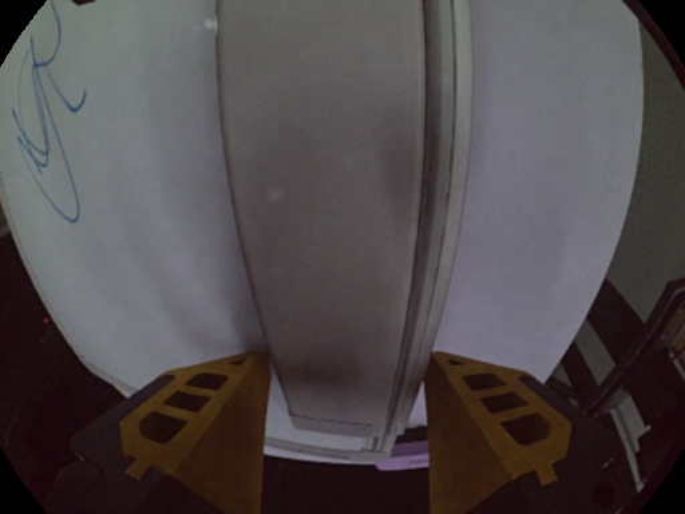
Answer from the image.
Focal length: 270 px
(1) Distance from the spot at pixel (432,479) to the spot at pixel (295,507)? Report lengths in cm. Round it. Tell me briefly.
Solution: Best guess: 107 cm.
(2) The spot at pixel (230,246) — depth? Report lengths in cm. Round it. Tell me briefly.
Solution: The camera is 7 cm from the spot at pixel (230,246).
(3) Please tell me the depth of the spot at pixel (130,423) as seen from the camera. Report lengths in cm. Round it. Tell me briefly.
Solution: I'd say 4 cm.
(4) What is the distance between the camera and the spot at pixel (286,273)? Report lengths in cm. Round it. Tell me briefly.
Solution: Roughly 6 cm from the viewpoint.
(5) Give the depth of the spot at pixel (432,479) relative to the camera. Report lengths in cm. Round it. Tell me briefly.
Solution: About 6 cm from the camera.
